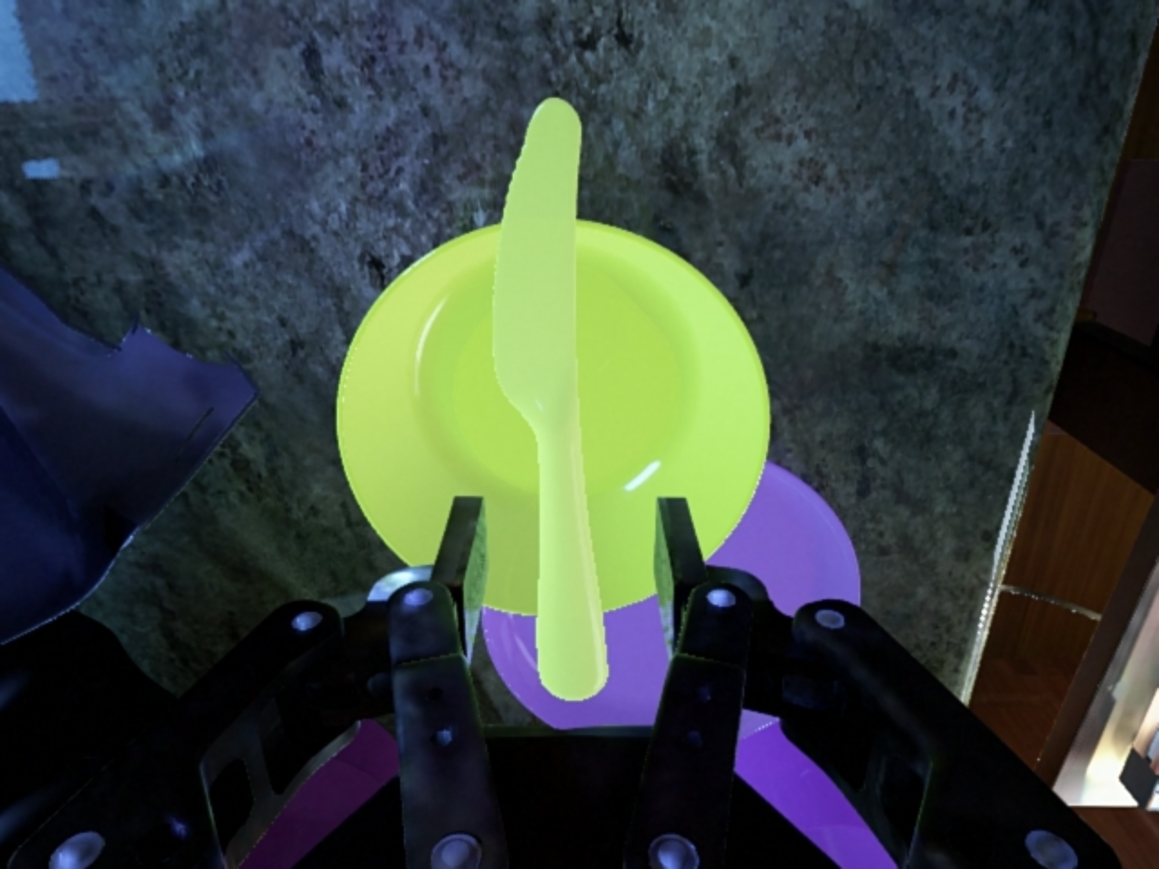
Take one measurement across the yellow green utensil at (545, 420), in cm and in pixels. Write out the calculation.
True span ~ 16.6 cm
Edges: (530, 119), (559, 698)
Span in pixels = sqrt((559 - 530)**2 + (698 - 119)**2) = 580 px
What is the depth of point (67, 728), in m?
0.41
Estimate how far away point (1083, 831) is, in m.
0.10
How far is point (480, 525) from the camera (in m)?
0.17
